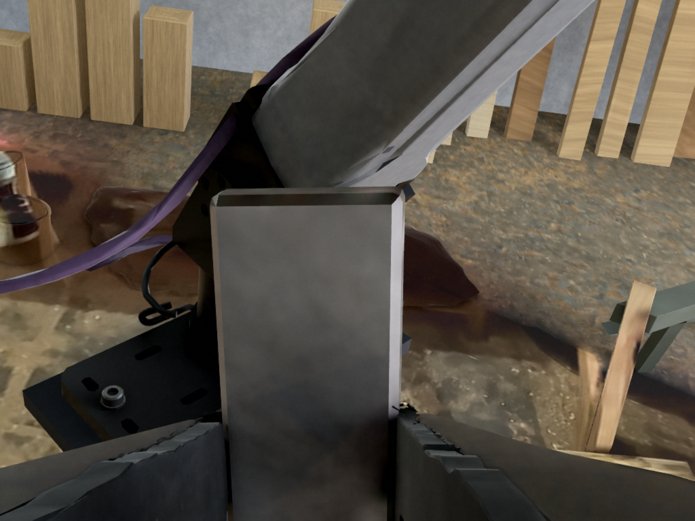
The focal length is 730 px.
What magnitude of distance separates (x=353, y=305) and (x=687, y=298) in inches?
71.67

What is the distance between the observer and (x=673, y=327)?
1803mm

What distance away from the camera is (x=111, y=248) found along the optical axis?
27.7 centimetres

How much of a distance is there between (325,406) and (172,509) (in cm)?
2.4

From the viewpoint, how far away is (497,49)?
222 mm

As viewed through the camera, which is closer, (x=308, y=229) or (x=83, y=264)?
(x=308, y=229)

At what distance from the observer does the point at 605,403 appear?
1.615 m

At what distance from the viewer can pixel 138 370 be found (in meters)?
0.374

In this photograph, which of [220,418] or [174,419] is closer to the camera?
[220,418]

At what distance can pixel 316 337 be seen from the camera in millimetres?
79

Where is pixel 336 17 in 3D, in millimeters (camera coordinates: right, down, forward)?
(-4, -87, 259)

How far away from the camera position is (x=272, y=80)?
0.302 metres

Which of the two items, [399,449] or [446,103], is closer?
[399,449]

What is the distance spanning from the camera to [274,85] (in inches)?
11.28

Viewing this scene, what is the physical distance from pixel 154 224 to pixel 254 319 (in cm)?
21.9

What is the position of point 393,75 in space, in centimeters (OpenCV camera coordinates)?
(1.5, -6.2, 24.2)
